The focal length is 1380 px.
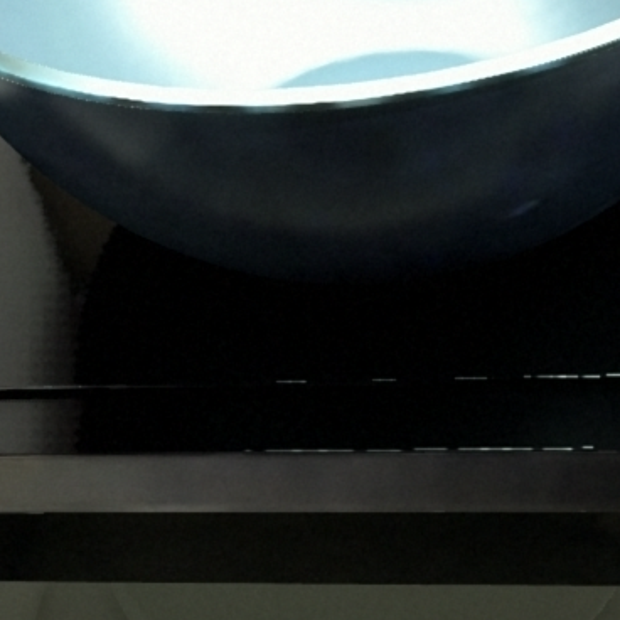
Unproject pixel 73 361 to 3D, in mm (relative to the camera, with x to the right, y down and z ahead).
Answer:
(-76, 17, 442)

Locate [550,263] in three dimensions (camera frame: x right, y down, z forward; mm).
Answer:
(78, -15, 445)

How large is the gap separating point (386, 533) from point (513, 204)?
117 millimetres

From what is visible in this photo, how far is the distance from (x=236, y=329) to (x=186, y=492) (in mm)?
58

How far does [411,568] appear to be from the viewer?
42.7cm

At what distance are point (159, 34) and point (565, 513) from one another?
0.246 metres

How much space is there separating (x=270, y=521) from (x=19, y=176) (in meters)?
0.180

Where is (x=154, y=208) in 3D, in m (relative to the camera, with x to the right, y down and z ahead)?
(-0.041, -0.027, 0.366)

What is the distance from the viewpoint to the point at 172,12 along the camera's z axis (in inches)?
21.01

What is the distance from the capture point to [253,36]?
0.543 meters

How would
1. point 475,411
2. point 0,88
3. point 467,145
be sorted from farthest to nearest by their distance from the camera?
point 475,411 > point 0,88 > point 467,145

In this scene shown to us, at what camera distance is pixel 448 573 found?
427mm

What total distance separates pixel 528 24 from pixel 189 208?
0.720ft

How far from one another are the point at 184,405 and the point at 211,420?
0.012m

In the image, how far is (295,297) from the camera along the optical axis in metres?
0.450

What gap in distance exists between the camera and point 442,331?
1.410 ft

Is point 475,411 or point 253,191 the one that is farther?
point 475,411

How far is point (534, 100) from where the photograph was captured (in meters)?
0.321

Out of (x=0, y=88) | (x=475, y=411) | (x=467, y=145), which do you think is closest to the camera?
(x=467, y=145)

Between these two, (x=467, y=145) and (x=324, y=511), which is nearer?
(x=467, y=145)

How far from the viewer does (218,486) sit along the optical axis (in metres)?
0.413

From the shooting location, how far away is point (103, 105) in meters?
0.332
